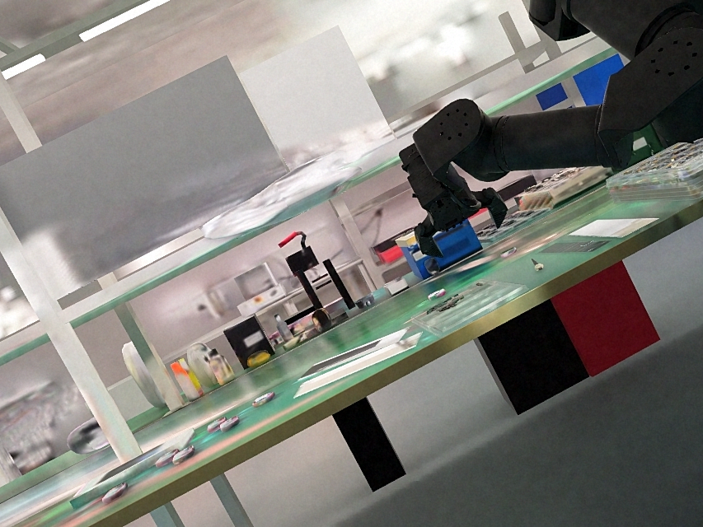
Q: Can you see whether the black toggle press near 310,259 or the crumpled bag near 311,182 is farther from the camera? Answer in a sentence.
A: The black toggle press is further.
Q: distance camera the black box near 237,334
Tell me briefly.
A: 6.1 feet from the camera.
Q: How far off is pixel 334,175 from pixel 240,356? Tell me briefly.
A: Best guess: 2.7 feet.
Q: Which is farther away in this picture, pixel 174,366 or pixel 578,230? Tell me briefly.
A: Pixel 174,366, by depth.
